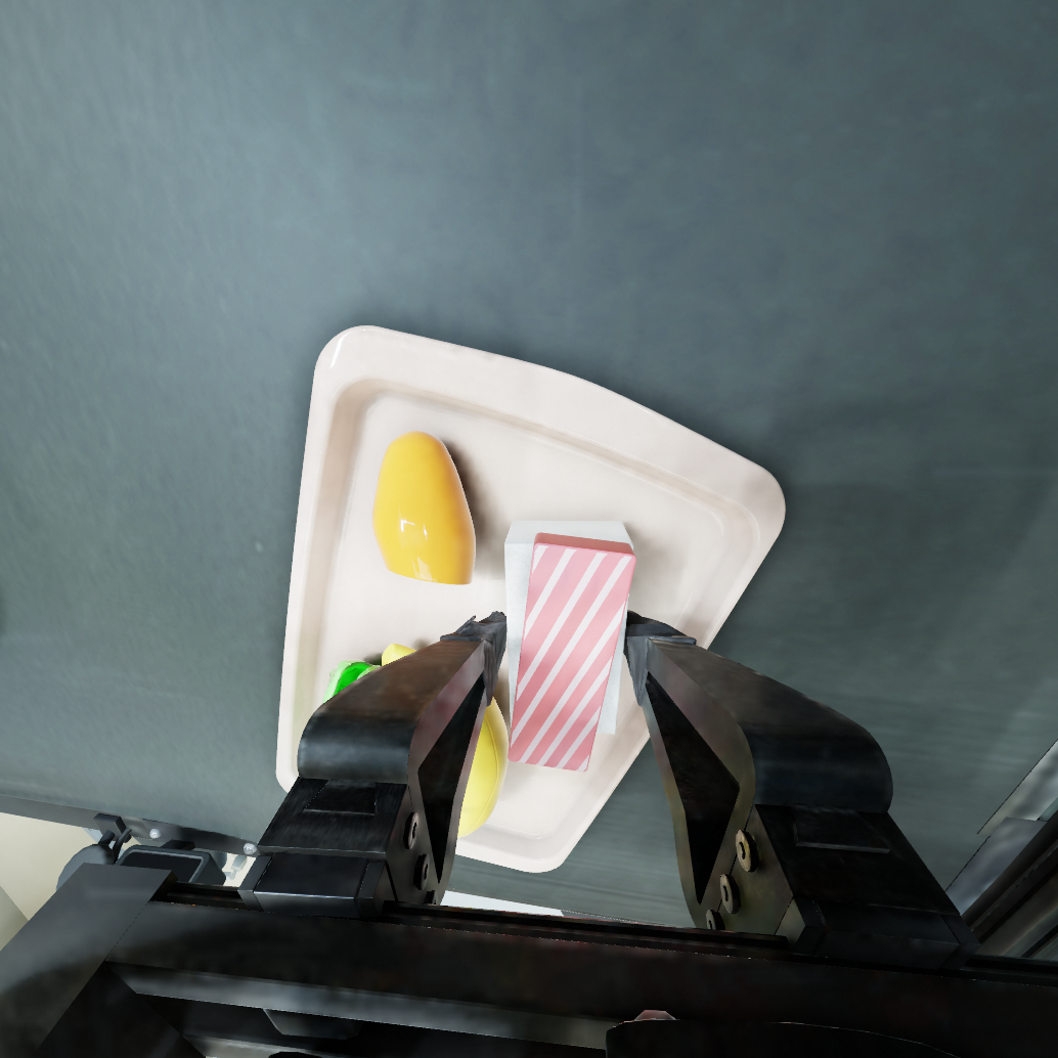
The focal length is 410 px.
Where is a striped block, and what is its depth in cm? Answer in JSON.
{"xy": [569, 610], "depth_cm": 10.8}
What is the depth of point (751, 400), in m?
0.123
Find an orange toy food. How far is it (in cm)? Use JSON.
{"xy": [411, 487], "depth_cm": 11.7}
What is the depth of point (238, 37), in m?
0.102
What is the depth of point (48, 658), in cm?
20.2
